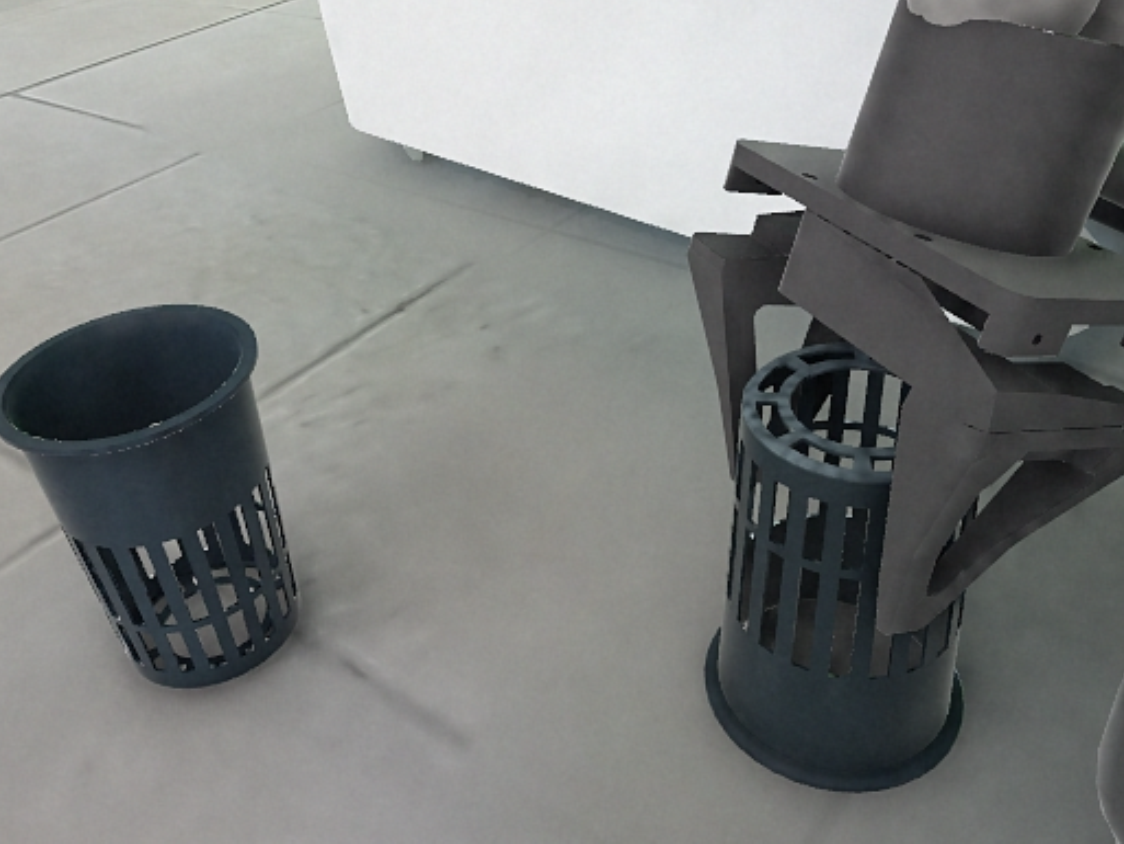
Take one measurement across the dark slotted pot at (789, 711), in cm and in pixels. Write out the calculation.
True size: about 13.1 cm
Edges: (831, 791), (839, 342)
Size in pixels = sqrt((839 - 831)^2 + (791 - 342)^2) = 449 px
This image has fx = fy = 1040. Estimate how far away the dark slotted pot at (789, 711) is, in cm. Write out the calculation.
Depth = focal length * true size / size in pixels = 1040 * 13.1 / 449 = 30.3 cm
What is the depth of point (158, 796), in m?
0.318
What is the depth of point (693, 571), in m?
0.379
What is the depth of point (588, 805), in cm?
30.3
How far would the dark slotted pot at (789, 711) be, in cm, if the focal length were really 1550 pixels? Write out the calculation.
Depth = focal length * true size / size in pixels = 1550 * 13.1 / 449 = 45.2 cm
